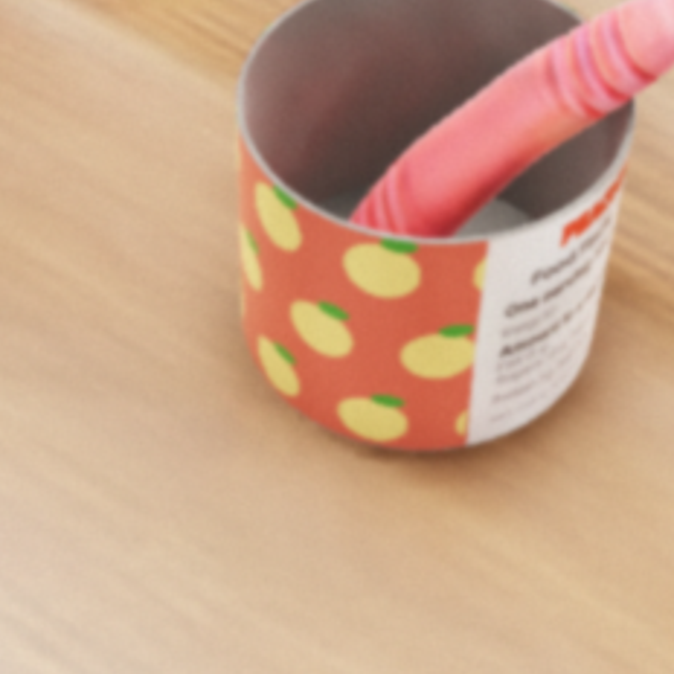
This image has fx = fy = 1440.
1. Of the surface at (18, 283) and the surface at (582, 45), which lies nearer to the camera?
The surface at (582, 45), by the look of it.
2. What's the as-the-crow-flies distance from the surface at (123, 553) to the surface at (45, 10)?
I'd say 0.135m.
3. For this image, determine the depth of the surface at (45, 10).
Estimated at 0.312m.
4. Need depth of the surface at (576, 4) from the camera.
It's roughly 0.314m from the lens.
